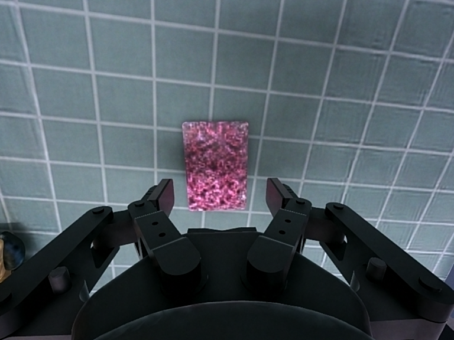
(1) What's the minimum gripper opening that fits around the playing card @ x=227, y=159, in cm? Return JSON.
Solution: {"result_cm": 5.6}
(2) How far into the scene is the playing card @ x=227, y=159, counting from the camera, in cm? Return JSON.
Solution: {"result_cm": 18.2}
